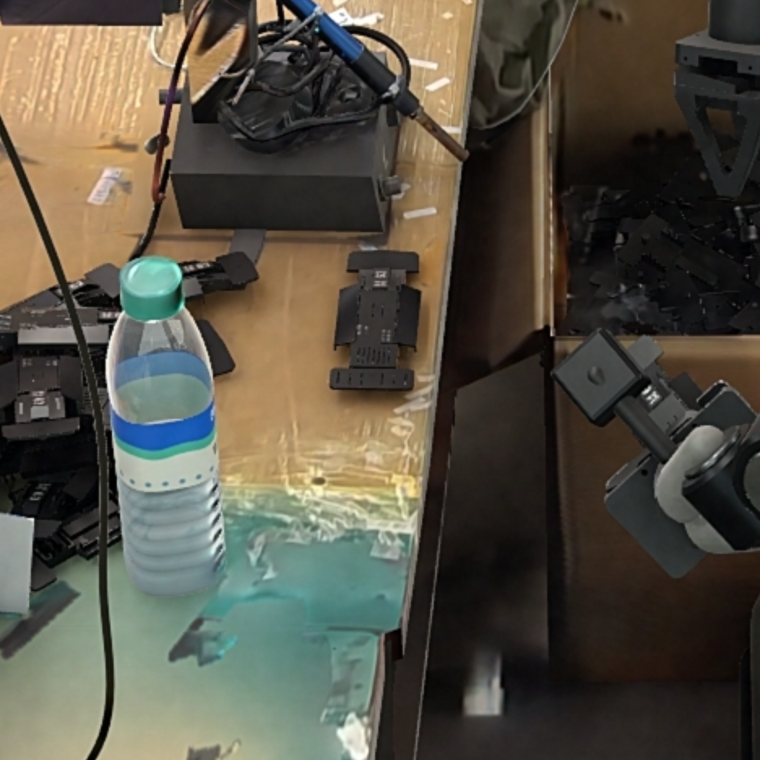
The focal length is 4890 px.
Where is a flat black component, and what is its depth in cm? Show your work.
Position in the image: (382, 315)
Opposite edges: (336, 317), (418, 324)
Size in the image = sqrt((418 - 336)^2 + (324 - 317)^2) = 82 px
Physical size ≈ 5.0 cm
Distance from the camera = focal length * physical size / size in the image = 4890 * 5.0 / 82 = 298.2 cm
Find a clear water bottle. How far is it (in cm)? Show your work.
Position in the image: (179, 479)
Opposite edges: (115, 457), (217, 448)
Size in the image = sqrt((217 - 115)^2 + (457 - 448)^2) = 102 px
Physical size ≈ 5.6 cm
Distance from the camera = focal length * physical size / size in the image = 4890 * 5.6 / 102 = 268.5 cm
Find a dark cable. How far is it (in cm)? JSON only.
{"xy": [338, 117], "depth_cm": 297.6}
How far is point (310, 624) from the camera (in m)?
2.749
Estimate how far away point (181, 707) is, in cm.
270.2
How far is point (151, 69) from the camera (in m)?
3.113
